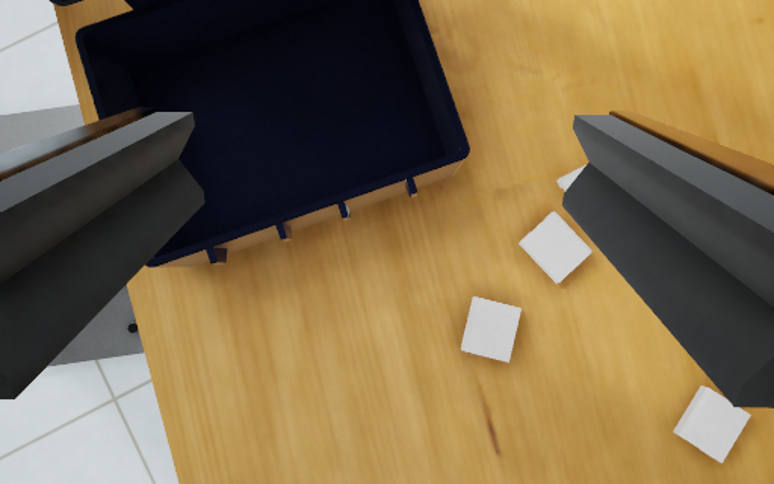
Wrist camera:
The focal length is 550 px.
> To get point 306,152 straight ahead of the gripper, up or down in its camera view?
Down
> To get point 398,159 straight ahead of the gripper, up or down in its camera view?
Down
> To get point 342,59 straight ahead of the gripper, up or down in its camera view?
Up
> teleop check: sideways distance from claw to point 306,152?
Left 3.3 centimeters
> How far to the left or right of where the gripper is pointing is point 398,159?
Right 0.5 centimeters
